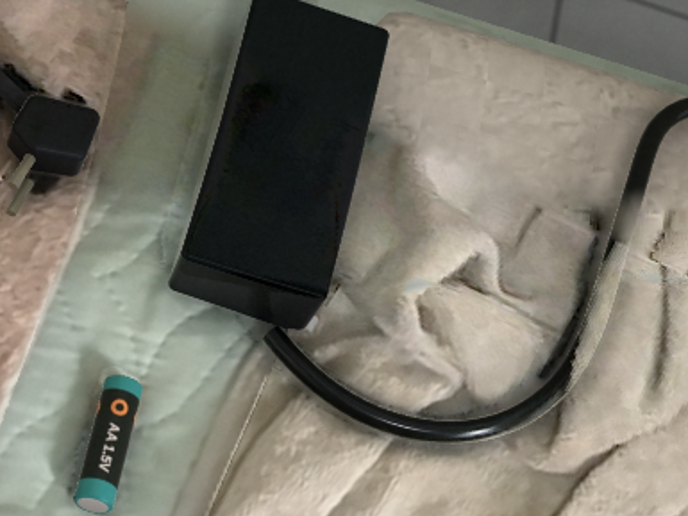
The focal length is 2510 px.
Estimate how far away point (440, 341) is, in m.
0.912
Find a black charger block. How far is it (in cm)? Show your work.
Location: (277, 95)
Edge pixels: (241, 313), (323, 9)
Apparent size = √((323 - 241)² + (313 - 9)²) = 315 px
True size ≈ 12.3 cm
Distance from the camera = focal length × true size / apparent size = 2510 × 12.3 / 315 = 98.0 cm
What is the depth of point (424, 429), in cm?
90.4
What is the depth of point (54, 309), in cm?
90.1
